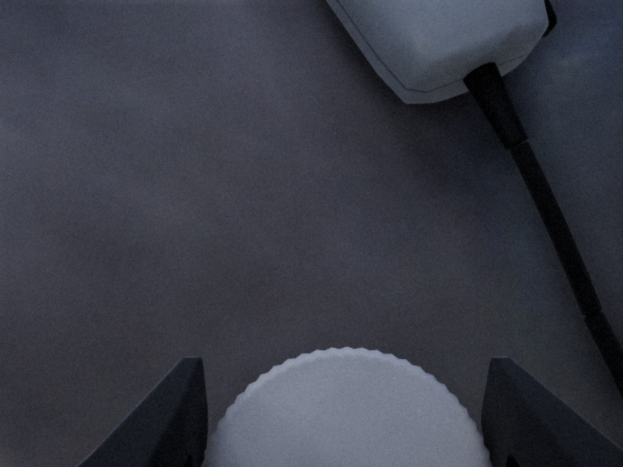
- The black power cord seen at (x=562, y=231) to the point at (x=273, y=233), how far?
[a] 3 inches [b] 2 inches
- [a] 3 inches
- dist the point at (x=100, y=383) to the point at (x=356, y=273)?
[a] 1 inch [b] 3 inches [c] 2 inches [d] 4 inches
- [b] 3 inches
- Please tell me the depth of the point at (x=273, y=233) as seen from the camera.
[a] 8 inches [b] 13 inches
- [a] 8 inches
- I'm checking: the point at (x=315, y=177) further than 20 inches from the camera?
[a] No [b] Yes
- [a] No
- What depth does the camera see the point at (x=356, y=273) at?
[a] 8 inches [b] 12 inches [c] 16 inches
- [a] 8 inches
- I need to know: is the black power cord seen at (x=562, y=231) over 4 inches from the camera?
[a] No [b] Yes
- [b] Yes
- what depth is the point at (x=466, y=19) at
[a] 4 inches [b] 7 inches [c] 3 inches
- [b] 7 inches
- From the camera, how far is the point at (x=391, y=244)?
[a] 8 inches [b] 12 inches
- [a] 8 inches
